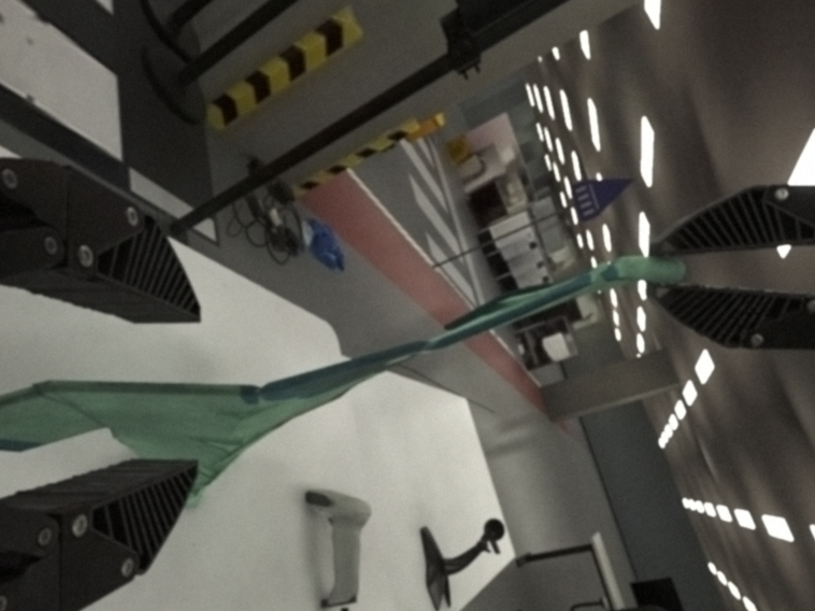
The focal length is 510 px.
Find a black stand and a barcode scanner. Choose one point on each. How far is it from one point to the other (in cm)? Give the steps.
Black stand: at (442, 569), depth ≈ 114.1 cm
Barcode scanner: at (353, 515), depth ≈ 70.0 cm
Difference in the image plane ≈ 30.6 cm
Depth difference = 114.1 − 70.0 = 44.1 cm
Distance = √(difference in the image plane² + depth difference²) = √(30.6² + 44.1²) = 53.7 cm
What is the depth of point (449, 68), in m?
1.438
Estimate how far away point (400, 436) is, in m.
1.267
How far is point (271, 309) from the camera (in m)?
0.829
